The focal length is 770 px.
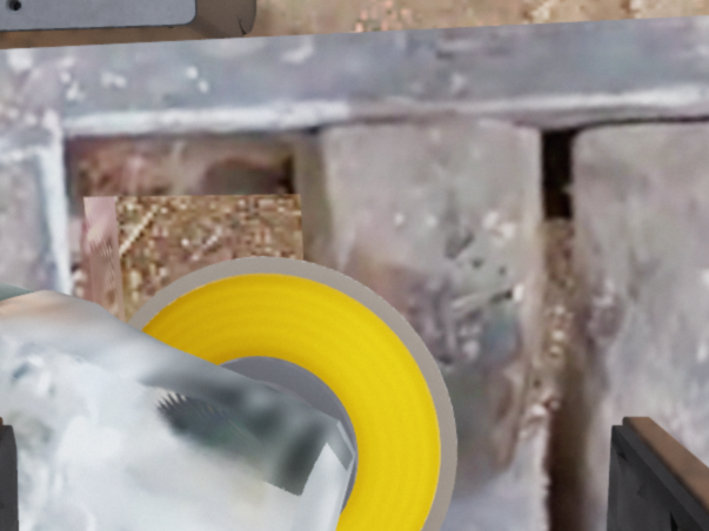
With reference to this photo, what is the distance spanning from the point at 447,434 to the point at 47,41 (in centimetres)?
58.1

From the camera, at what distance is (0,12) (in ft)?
1.974

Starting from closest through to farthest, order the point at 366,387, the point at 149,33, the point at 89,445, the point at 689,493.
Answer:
1. the point at 689,493
2. the point at 89,445
3. the point at 366,387
4. the point at 149,33

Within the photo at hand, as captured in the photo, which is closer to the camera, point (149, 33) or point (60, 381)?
point (60, 381)

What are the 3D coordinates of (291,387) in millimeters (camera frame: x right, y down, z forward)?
(-17, 32, 208)

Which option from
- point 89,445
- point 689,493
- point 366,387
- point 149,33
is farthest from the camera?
point 149,33

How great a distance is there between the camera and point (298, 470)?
160 mm

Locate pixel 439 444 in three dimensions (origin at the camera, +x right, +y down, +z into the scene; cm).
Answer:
(2.3, 4.9, 21.5)

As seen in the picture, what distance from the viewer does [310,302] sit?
21.4 centimetres

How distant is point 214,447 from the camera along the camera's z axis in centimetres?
15.6

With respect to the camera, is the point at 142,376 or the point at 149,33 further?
the point at 149,33

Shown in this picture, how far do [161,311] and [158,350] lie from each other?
38 mm

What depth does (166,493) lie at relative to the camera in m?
0.152

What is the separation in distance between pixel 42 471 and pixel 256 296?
0.255 feet

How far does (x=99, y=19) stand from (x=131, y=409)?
518 mm

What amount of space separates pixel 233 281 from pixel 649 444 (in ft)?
0.444

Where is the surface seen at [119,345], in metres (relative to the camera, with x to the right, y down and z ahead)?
(-0.053, 0.018, 0.178)

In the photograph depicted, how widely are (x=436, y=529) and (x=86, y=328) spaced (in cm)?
11.0

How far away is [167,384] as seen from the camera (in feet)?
0.555

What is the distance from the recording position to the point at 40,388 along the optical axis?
0.154 metres

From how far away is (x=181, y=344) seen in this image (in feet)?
0.721

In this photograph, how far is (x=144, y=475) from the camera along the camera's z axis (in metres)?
0.152
